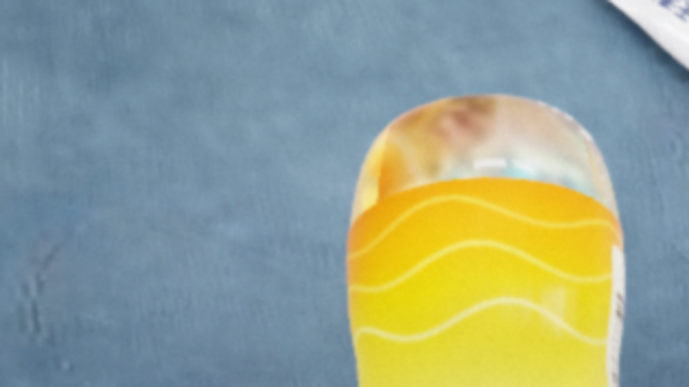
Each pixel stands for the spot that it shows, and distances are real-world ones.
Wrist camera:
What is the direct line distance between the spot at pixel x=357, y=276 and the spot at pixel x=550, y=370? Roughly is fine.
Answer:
2 in
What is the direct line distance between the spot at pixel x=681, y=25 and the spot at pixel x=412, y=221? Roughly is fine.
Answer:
9 in
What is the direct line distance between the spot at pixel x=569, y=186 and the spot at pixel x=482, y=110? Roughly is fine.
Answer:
1 in
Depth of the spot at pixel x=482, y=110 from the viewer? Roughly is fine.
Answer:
5 in
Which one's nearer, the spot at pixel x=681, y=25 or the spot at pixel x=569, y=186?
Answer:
The spot at pixel x=569, y=186
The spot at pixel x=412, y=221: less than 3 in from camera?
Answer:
No
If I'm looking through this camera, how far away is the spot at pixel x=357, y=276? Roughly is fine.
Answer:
5 in
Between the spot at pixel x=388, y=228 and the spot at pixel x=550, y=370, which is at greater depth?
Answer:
The spot at pixel x=388, y=228
